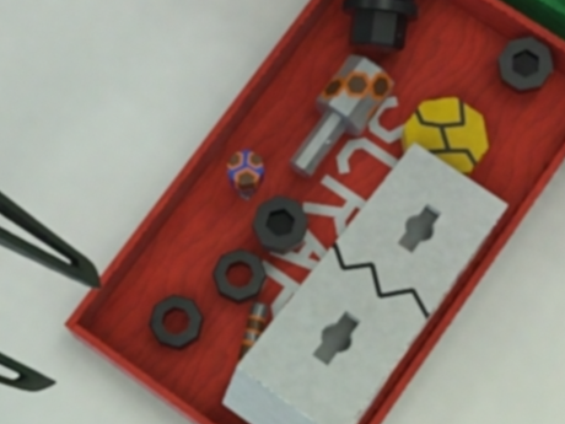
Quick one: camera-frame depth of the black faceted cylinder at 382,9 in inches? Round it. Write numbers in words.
Twenty-eight inches.
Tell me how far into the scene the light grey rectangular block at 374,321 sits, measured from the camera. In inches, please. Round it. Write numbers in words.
Twenty-five inches.
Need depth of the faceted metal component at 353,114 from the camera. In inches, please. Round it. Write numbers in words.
Twenty-eight inches.
